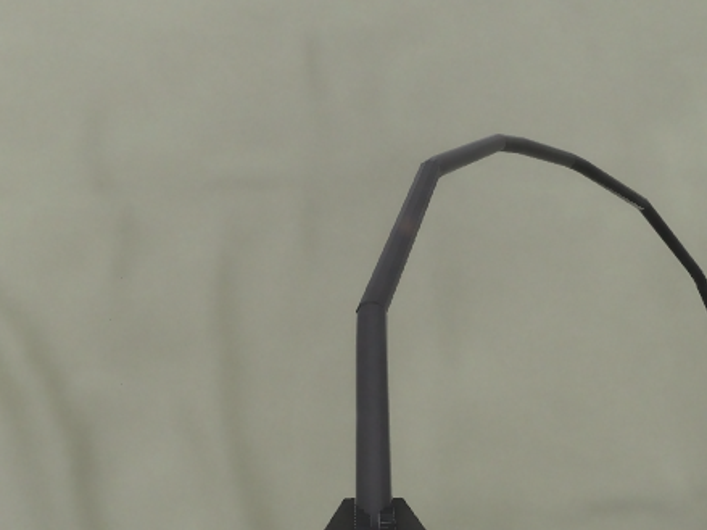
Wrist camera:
The spot at pixel (182, 160) is how far from the camera? A rough figure will do.
Roughly 49 cm.
I'd like to know the distance between the smartphone cable near (405, 236) and the spot at pixel (15, 529). A rough figure will do.
Roughly 29 cm.
How far does the smartphone cable near (405, 236) lie from the point of view of this shot? A rough figure will do.
Roughly 15 cm.
